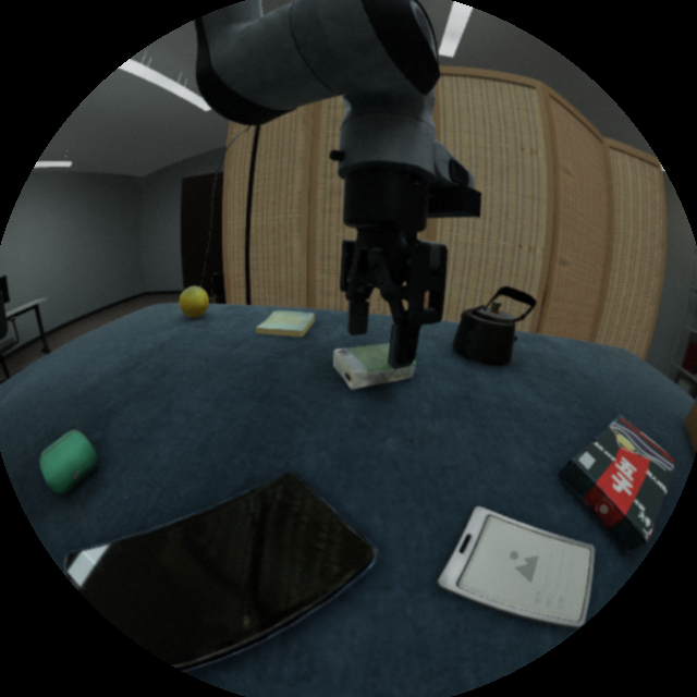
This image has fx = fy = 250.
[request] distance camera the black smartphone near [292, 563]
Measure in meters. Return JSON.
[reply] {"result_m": 0.080}
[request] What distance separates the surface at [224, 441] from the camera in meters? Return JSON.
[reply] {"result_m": 0.159}
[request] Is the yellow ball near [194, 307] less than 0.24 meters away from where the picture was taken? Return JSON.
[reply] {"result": false}
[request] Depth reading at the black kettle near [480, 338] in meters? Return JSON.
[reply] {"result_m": 0.289}
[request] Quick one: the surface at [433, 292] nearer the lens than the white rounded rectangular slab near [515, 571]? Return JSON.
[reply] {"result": false}
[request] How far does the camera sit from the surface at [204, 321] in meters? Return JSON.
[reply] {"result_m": 0.410}
